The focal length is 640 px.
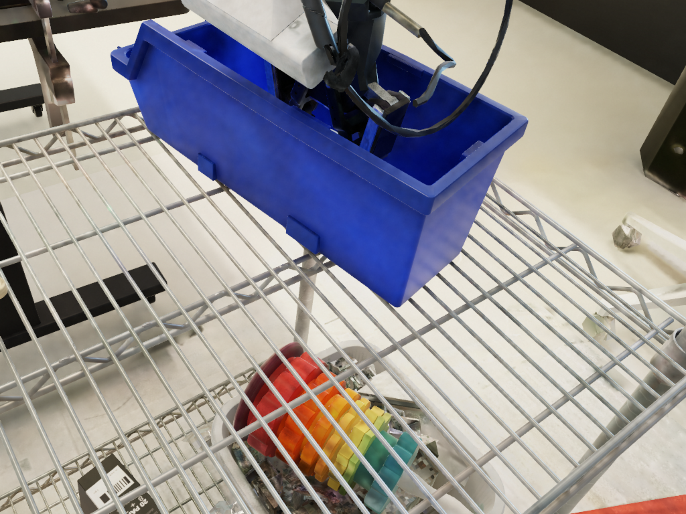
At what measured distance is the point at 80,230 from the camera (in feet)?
5.007

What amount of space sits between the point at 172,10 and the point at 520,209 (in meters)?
1.249

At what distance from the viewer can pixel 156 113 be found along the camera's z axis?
1.958 ft

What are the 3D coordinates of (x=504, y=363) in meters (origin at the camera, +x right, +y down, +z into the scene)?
(0.122, 0.081, 0.481)

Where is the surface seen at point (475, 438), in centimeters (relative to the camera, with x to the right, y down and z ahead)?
(26.2, 35.9, 125.3)

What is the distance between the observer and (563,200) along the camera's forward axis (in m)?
1.848

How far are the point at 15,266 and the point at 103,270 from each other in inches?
13.85

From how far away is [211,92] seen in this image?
0.510m

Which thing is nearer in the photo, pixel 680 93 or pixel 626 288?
pixel 626 288

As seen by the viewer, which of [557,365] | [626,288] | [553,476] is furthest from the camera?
[557,365]

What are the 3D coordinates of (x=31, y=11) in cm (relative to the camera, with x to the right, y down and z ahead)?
(-34.6, -27.3, 70.7)

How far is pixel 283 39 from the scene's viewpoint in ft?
1.238

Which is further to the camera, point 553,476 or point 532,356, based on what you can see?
point 532,356

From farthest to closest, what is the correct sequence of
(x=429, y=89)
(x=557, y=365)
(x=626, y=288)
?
(x=557, y=365)
(x=626, y=288)
(x=429, y=89)

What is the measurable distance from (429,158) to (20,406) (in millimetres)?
1003

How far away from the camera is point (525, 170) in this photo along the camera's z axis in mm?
1934

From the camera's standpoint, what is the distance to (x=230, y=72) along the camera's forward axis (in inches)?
18.69

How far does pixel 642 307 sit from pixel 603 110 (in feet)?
6.273

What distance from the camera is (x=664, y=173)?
1.920 meters

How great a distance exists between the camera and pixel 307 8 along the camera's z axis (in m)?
0.349

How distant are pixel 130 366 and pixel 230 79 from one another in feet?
3.090

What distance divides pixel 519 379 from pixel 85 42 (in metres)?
2.126

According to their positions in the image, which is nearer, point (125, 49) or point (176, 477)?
point (125, 49)
